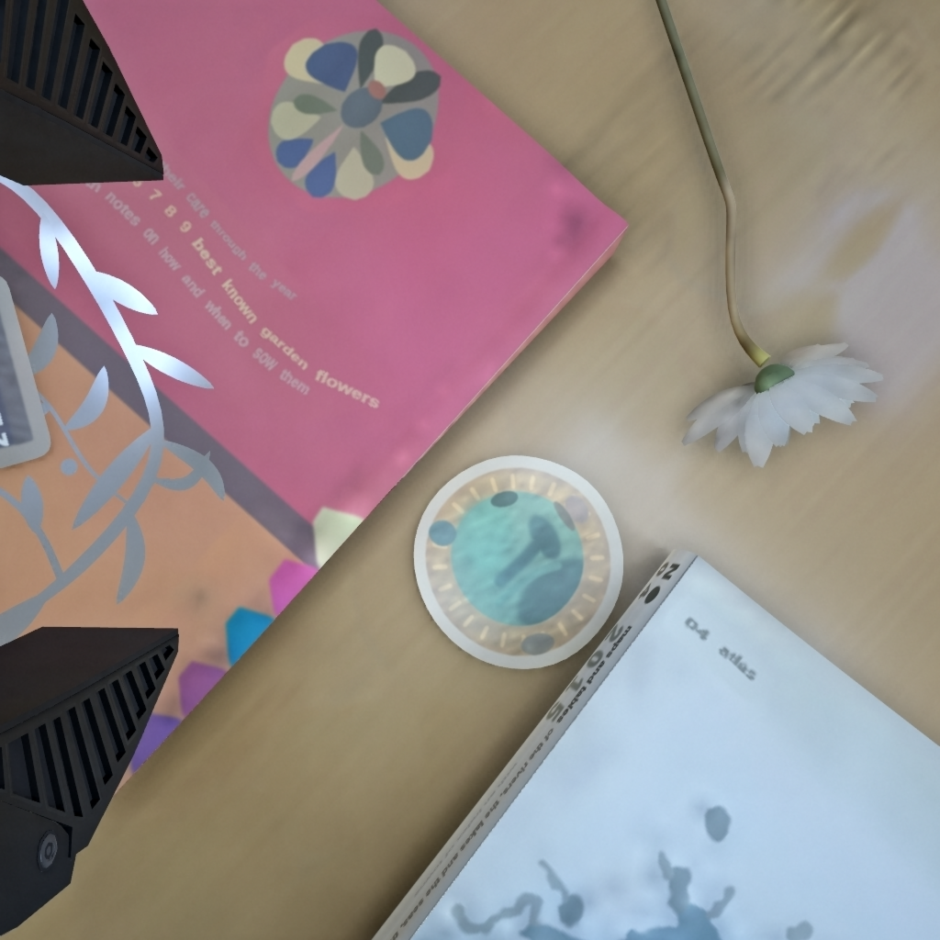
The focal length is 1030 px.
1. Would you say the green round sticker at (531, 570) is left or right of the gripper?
right
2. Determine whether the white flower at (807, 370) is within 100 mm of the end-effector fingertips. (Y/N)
N
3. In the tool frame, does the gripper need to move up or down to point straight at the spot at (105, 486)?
down
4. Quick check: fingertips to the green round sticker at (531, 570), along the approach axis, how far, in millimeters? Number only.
111
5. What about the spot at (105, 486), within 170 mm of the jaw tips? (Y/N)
Y
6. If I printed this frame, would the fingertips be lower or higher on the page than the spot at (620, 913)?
higher
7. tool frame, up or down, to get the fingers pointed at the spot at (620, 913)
down
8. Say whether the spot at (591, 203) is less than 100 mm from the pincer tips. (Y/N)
N
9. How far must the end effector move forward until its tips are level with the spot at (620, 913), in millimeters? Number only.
74
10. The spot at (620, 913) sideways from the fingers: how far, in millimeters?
100 right
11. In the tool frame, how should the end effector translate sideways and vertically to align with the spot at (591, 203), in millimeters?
91 right / 59 up
